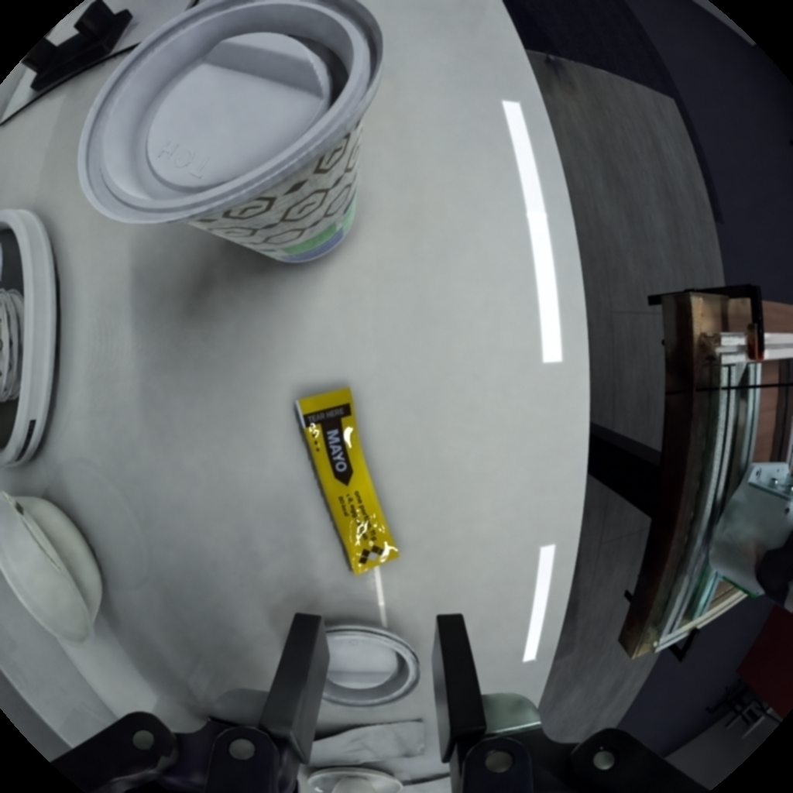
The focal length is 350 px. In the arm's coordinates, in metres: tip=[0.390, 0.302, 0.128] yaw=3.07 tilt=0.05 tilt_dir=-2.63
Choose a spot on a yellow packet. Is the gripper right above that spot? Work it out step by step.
Yellow packet: pixel (366, 519)
Where the gripper would land: (379, 486)
Gap right in the image ≈ -0.007 m
Gap up in the image ≈ -0.018 m
Image right, in the arm's axes = (cos(yaw), sin(yaw)) = (cos(3.07), sin(3.07)) = (-0.997, 0.072)
Image up, in the arm's axes = (-sin(yaw), cos(yaw)) = (-0.072, -0.997)
Move = gap right · image right + gap up · image up = -0.007 · (-0.997, 0.072) + (-0.018) · (-0.072, -0.997) = (0.008, 0.017) m
Target = tip + move = (0.390, 0.302) + (0.008, 0.017) = (0.398, 0.319) m
Distance to move = √(0.008² + 0.017²) = 0.019 m
Lined up (within 0.02 m)? 0.019 < 0.02, so yes
